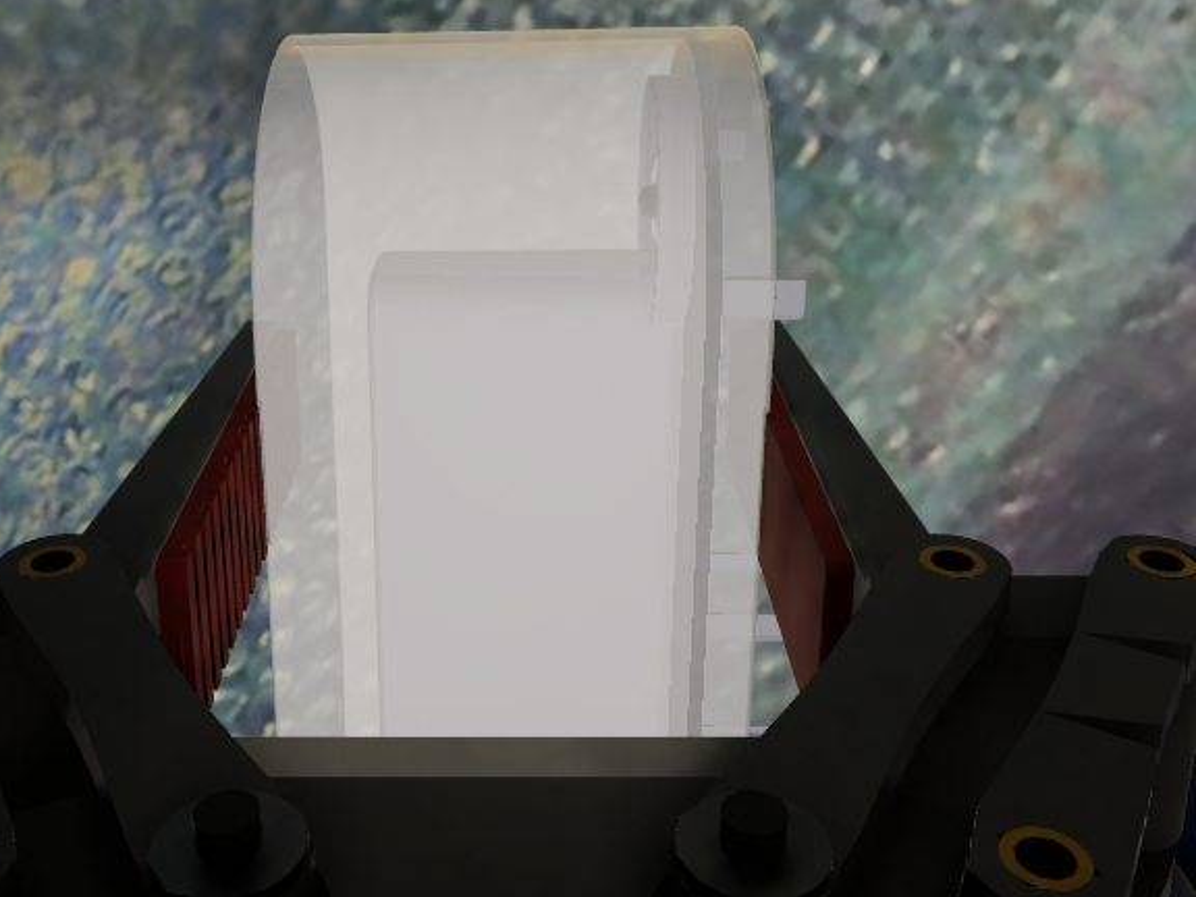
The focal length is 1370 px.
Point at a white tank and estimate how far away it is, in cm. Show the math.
Location: (607, 412)
Opposite edges: (255, 381), (770, 381)
Apparent size = 770 - 255 = 515 px
Real size ≈ 6.6 cm
Distance = focal length · real size / apparent size = 1370 · 6.6 / 515 = 17.6 cm
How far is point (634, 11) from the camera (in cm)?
27.7
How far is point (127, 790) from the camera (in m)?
0.10
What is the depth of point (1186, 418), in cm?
31.3
